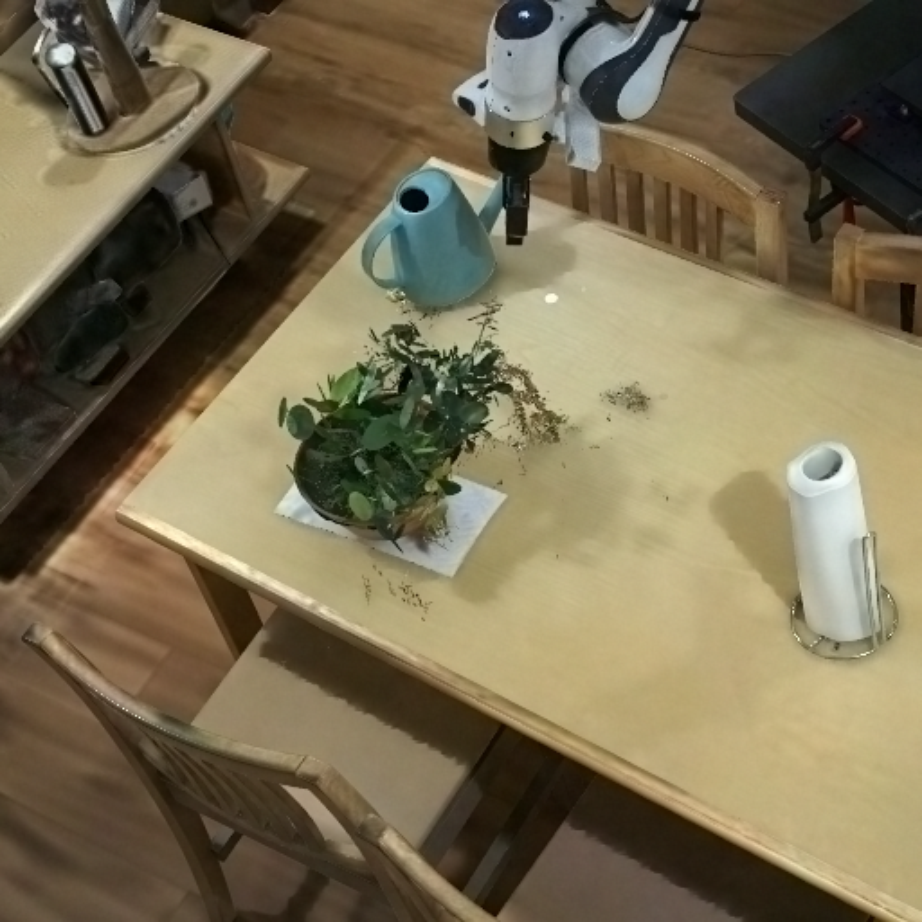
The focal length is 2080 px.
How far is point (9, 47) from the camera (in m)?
4.027
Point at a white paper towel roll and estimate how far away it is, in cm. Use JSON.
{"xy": [840, 595], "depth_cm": 241.9}
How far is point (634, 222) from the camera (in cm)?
305.6
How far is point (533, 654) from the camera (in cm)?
256.7
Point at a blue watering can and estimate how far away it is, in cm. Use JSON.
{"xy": [429, 198], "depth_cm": 285.2}
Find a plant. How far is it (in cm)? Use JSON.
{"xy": [389, 467], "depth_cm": 258.3}
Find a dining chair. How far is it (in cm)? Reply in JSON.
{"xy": [672, 157], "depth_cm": 291.7}
